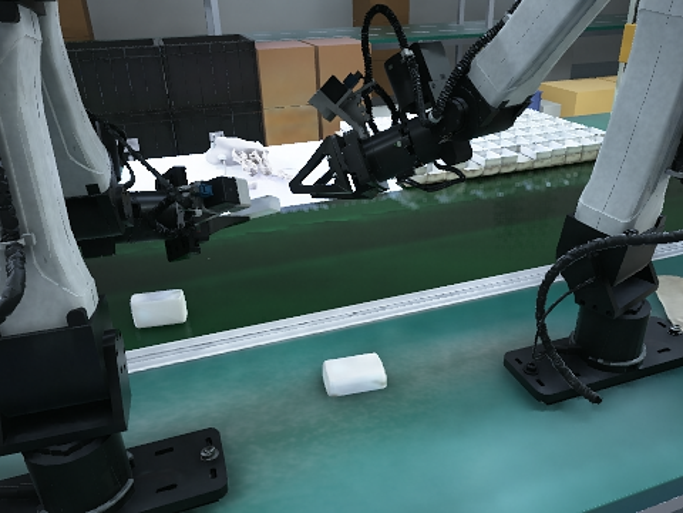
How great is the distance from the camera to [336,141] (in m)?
0.638

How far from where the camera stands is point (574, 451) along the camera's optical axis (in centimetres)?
46.4

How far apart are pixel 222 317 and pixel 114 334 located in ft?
0.927

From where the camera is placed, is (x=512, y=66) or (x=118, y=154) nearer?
(x=512, y=66)

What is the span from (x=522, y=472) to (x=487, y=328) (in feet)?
0.679

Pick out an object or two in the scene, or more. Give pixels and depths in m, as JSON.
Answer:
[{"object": "rectangular container", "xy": [339, 374], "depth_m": 0.540}]

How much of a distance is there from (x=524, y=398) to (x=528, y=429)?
0.042m

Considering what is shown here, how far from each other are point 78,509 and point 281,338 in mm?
271

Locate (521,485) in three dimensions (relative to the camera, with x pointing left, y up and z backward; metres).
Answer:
(-0.141, -0.179, -0.435)

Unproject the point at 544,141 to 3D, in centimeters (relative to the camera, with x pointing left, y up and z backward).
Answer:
(-43.6, 24.6, -119.1)

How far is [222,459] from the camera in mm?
452

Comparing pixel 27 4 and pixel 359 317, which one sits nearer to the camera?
pixel 27 4

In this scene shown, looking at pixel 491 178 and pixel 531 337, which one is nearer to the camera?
pixel 531 337

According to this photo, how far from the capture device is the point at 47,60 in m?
0.417

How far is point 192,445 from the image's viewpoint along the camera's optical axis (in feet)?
1.533

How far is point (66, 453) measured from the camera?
1.257ft

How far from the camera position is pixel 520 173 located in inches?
44.60

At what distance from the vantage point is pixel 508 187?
3.474 ft
